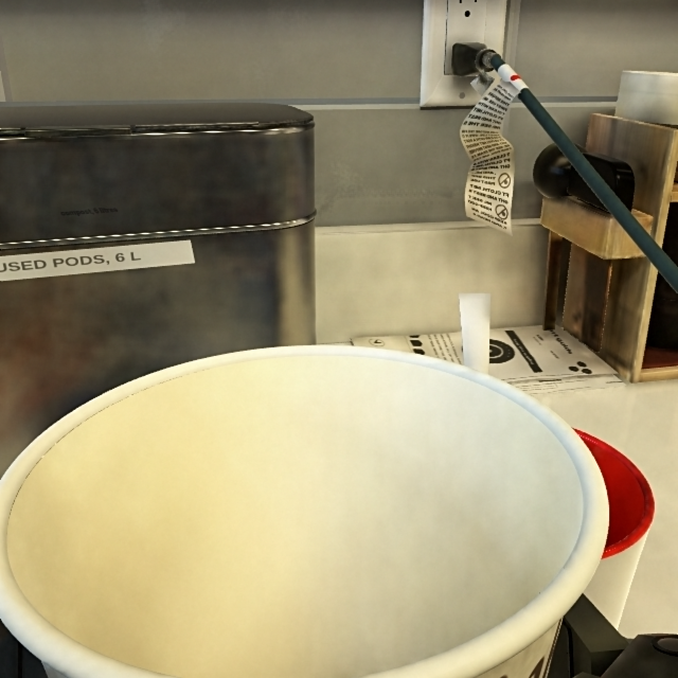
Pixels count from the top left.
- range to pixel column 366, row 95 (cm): 58
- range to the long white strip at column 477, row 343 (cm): 29
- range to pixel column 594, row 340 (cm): 57
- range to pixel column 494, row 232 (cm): 63
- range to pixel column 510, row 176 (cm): 56
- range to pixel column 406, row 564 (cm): 15
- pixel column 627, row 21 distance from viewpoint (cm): 60
